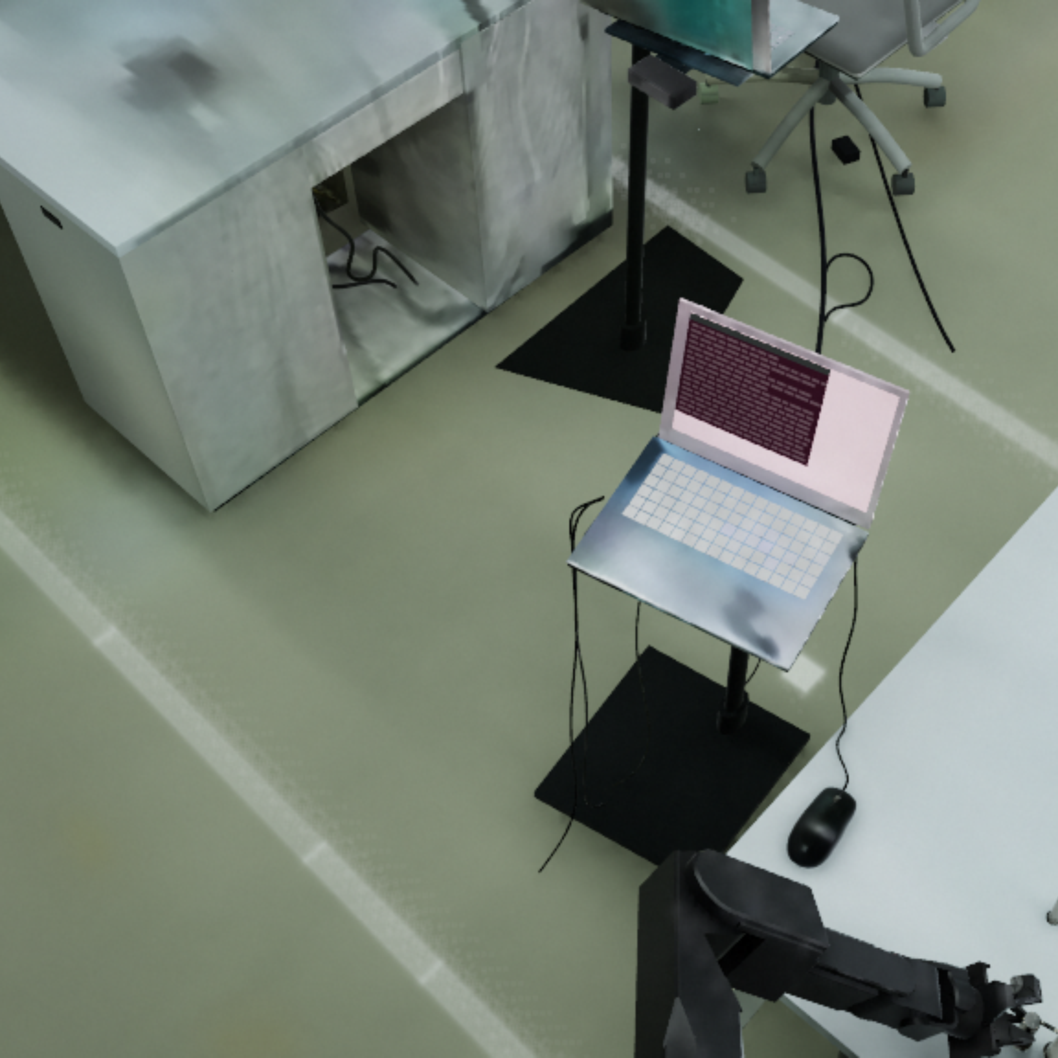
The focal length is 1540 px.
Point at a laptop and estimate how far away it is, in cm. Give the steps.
Pixel: (776, 395)
Edge pixels: (684, 622), (804, 348)
Size in the image = √((804 − 684)² + (622 − 348)²) = 299 px
True size ≈ 37.5 cm
Depth = focal length × true size ÷ size in the image = 1540 × 37.5 ÷ 299 = 193.1 cm
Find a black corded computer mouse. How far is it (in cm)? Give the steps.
Pixel: (831, 814)
Edge pixels: (795, 865), (844, 791)
Size in the image = √((844 − 795)² + (865 − 791)²) = 89 px
True size ≈ 11.7 cm
Depth = focal length × true size ÷ size in the image = 1540 × 11.7 ÷ 89 = 202.4 cm
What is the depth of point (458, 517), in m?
3.197
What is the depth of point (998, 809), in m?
1.983
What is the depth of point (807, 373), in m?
1.913
